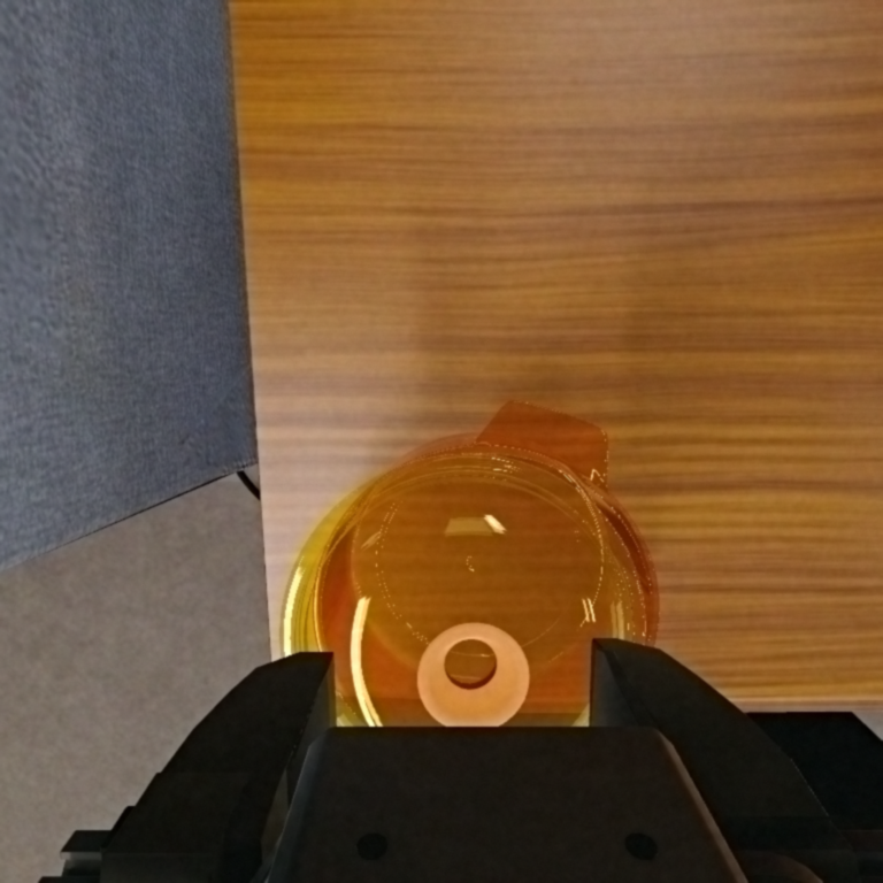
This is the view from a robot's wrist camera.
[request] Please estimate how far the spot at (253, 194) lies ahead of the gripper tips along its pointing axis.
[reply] Looks like 8.2 cm.
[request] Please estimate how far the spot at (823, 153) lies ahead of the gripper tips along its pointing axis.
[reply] Looks like 7.8 cm.
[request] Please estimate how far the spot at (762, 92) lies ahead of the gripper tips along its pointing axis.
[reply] Looks like 7.9 cm.
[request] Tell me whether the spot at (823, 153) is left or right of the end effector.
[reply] The answer is right.
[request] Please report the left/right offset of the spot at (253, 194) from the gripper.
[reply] 5.6 cm to the left.
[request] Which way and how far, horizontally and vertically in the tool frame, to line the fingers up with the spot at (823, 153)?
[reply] It's 10.0 cm to the right and 11.4 cm up.
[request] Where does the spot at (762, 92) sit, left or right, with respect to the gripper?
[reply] Easy: right.
